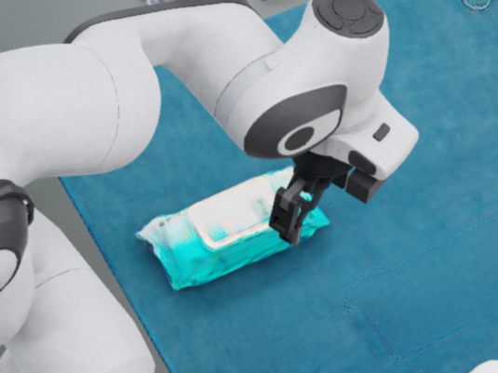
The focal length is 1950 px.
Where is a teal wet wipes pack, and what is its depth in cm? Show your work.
Position in the image: (204, 253)
Edges: (212, 196), (240, 266)
Size in the image = √((240 − 212)² + (266 − 196)²) = 75 px
Physical size ≈ 9.0 cm
Distance = focal length × physical size ÷ size in the image = 1950 × 9.0 ÷ 75 = 234.0 cm
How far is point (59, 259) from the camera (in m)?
1.838
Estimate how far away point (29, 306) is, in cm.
173.7
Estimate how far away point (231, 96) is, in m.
1.794
